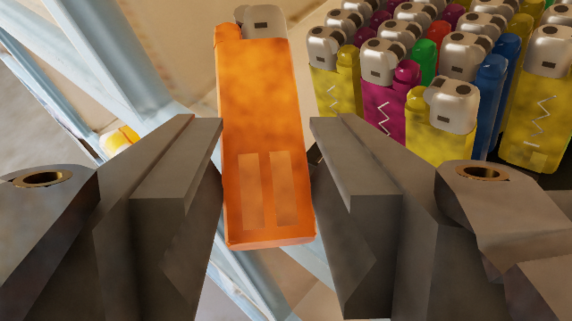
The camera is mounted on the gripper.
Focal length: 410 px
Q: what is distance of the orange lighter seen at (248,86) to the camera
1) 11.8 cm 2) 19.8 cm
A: 1
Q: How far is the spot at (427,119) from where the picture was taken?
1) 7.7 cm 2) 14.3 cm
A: 2
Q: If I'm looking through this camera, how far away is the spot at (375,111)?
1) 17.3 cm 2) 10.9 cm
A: 1
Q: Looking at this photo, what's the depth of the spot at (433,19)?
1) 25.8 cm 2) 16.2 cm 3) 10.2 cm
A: 2
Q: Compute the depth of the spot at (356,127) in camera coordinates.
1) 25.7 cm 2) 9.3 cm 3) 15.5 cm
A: 2
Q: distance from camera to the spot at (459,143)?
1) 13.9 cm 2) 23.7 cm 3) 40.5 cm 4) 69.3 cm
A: 1
